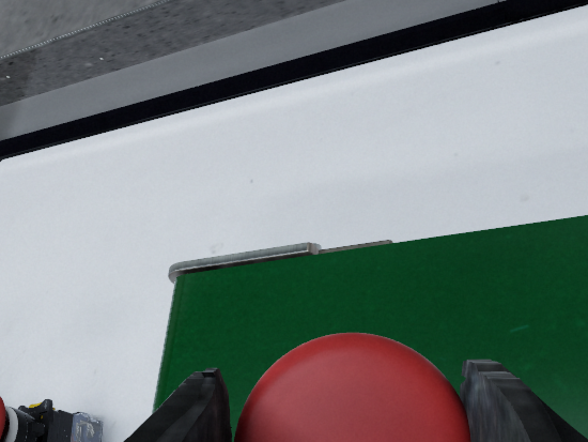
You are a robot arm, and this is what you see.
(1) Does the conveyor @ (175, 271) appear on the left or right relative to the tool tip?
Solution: Left.
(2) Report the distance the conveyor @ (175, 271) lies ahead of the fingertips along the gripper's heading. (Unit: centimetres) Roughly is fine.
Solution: 19 cm.
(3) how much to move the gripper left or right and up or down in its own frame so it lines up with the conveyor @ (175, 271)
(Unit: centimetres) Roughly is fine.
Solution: Left 8 cm, down 6 cm.
